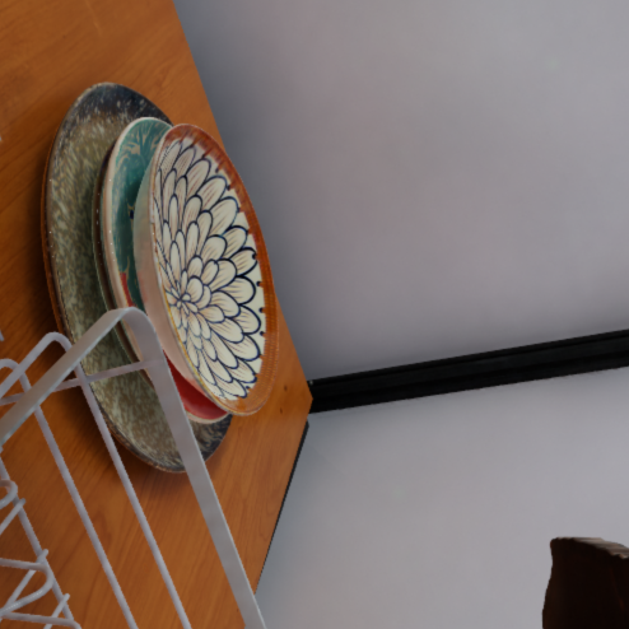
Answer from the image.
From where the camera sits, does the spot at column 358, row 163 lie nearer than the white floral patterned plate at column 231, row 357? No.
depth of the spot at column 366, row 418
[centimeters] Around 101.0 centimeters.
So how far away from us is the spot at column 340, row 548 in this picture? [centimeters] Looks like 82.3 centimeters.
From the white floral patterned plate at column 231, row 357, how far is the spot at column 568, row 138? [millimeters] 420 millimeters or so.
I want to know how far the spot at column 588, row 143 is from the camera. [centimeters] Depth: 87.9 centimeters.
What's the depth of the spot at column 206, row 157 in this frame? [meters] 0.663 meters or so.
